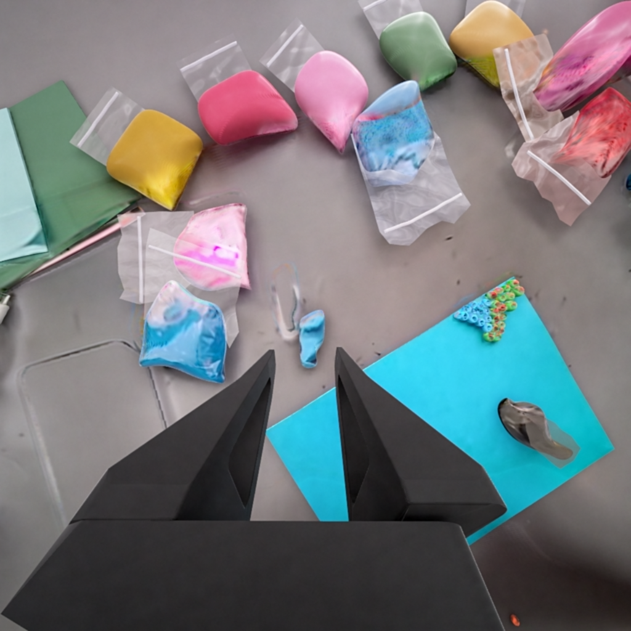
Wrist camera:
How far apart, point to point, are the light blue clay bag located at x=387, y=128 and the magenta clay bag located at x=549, y=89?
[A] 24.2 centimetres
[B] 11.4 centimetres
[B] 11.4 centimetres
How far are the red clay bag located at x=584, y=168 and the golden clay bag located at x=142, y=157 from each other?
[A] 29.4 centimetres
[B] 17.4 centimetres
[C] 49.4 centimetres
[A] 29.4 centimetres
Give an estimate of the distance between the crimson clay bag located at x=232, y=101 and point x=467, y=49.
[A] 5.7 centimetres
[B] 16.8 centimetres
[C] 28.9 centimetres
[D] 9.8 centimetres
[B] 16.8 centimetres
Can you tell how far the red clay bag located at x=584, y=168 is from the camera?
[A] 14.3 centimetres
[B] 30.3 centimetres
[C] 20.9 centimetres
[D] 9.9 centimetres
[A] 14.3 centimetres
How far is the golden clay bag located at x=142, y=157 from me, looking through this camera?
[A] 8.0 centimetres
[B] 13.1 centimetres
[B] 13.1 centimetres
